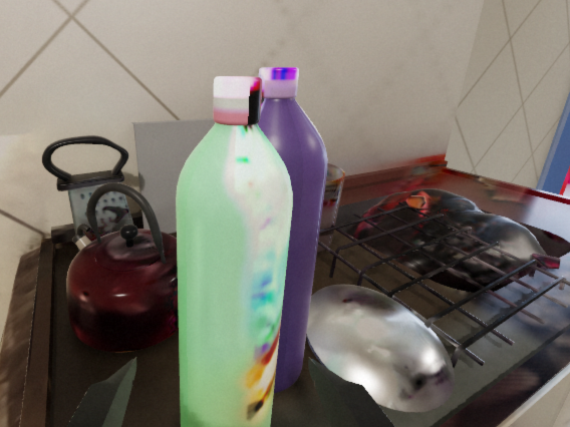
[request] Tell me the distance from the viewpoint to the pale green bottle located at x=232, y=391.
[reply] Approx. 20.7 cm.
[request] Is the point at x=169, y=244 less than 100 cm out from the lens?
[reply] Yes.
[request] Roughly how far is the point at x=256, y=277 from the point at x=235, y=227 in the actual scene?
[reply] Approx. 3.4 cm.
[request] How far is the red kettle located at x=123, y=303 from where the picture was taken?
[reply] Approx. 33.0 cm.
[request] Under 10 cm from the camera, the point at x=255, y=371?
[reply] No.
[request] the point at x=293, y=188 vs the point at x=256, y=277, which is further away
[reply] The point at x=293, y=188.
